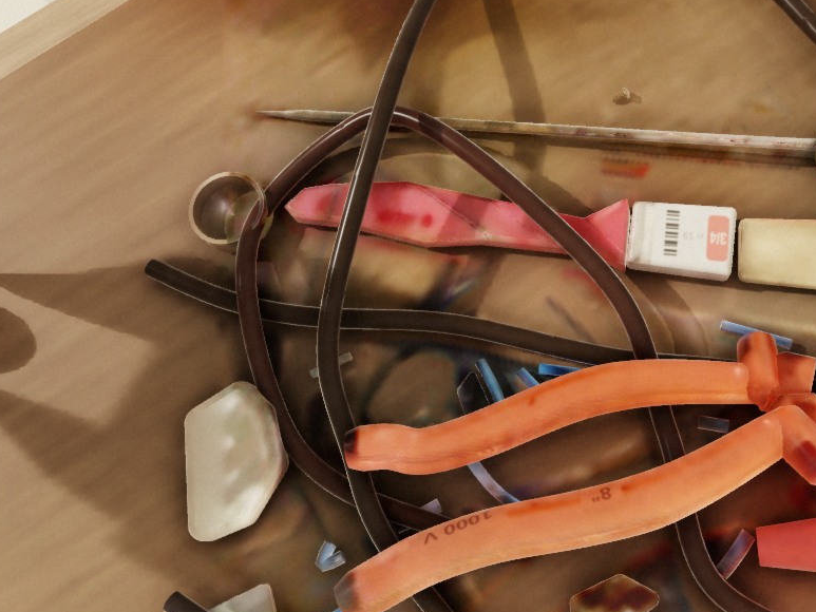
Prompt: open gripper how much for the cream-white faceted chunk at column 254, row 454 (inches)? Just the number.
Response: 1.2

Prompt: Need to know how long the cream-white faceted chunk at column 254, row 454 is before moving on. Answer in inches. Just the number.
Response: 1.7

